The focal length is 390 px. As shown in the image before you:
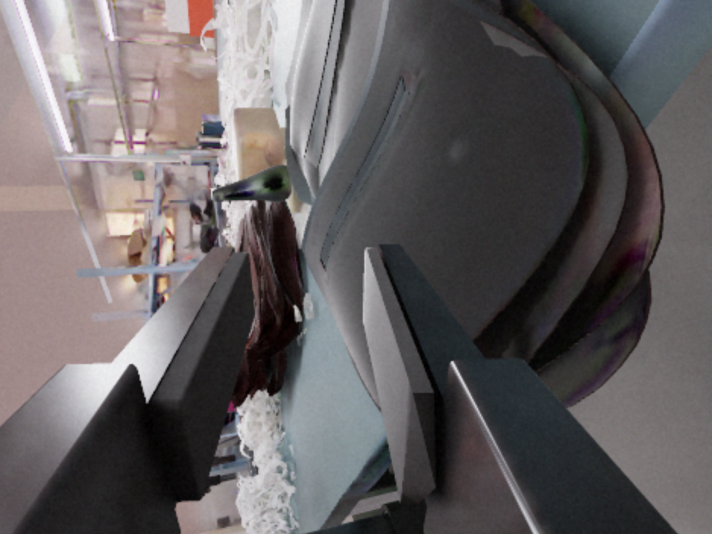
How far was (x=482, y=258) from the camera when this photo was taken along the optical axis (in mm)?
202

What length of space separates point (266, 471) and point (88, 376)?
111.9 cm

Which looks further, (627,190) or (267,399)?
(267,399)

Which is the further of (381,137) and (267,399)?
(267,399)

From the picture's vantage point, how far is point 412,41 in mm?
252

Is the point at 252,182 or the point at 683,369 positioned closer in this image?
the point at 683,369

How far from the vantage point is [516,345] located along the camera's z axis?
0.201 m

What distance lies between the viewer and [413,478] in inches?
1.58

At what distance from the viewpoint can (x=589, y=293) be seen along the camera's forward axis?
0.581ft

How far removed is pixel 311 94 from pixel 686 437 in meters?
0.474

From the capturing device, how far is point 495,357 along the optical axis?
0.215 metres

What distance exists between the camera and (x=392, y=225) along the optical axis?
0.272m

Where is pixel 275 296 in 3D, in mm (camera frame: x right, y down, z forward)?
(-159, 59, 737)

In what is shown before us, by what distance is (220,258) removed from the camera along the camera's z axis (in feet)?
0.224

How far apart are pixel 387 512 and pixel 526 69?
53.5 centimetres

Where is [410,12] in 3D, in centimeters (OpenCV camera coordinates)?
(3.0, -15.2, 24.8)
